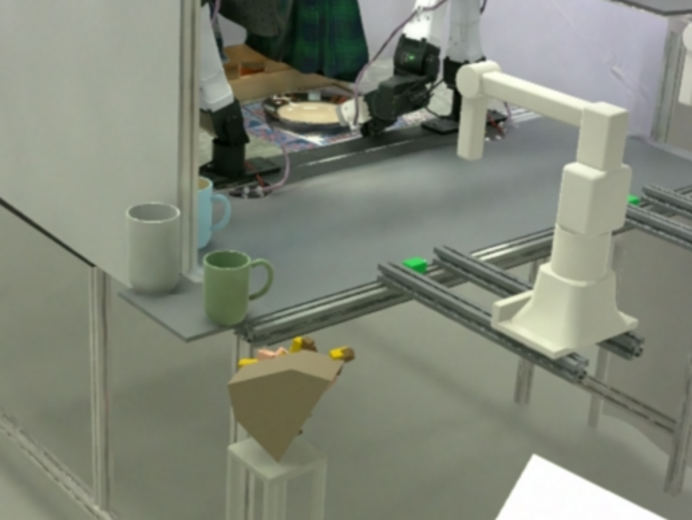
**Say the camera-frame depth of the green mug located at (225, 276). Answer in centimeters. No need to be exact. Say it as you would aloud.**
One hundred eighty-five centimetres.

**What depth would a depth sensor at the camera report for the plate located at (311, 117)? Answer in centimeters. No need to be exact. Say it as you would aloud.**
Two hundred seventy-nine centimetres.

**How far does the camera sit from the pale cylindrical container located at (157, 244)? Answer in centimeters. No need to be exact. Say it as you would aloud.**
One hundred ninety-three centimetres.

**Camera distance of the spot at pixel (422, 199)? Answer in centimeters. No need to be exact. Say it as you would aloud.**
Two hundred forty centimetres.

